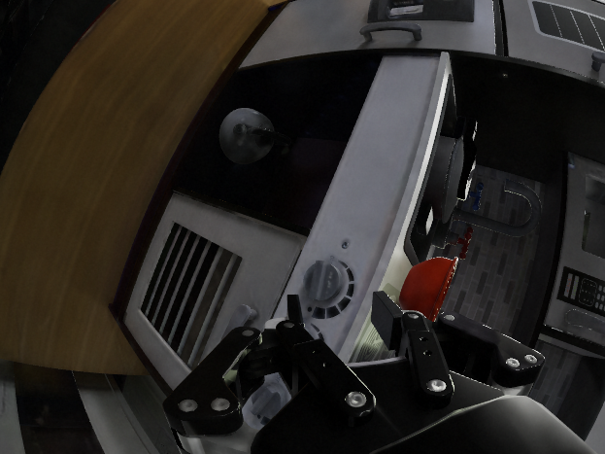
### The grey kettle near (241, 121) is less than 91 cm from camera, true?
Yes

### When you look at this picture and think about how far things are from the camera, which would you say is nearer, pixel (514, 157) or pixel (541, 345)?
Pixel (541, 345)

### What's the straight distance from the red bowl near (436, 276) over to the grey kettle near (241, 121)?
45 cm

### Is the red bowl near (436, 276) less than 13 cm away from where the picture was taken?
No

### Give me the range from the camera to pixel (419, 119).
28 cm

### Could you tell me how far apart pixel (218, 404) and pixel (514, 157) really are?
56 cm

